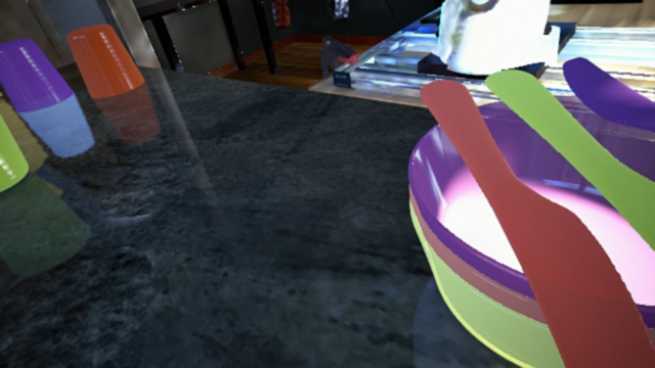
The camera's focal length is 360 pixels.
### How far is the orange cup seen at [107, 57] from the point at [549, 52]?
624 millimeters

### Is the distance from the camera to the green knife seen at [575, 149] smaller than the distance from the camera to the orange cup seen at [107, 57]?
yes

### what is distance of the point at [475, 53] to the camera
511 millimeters

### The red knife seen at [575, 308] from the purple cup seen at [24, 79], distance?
644 millimeters

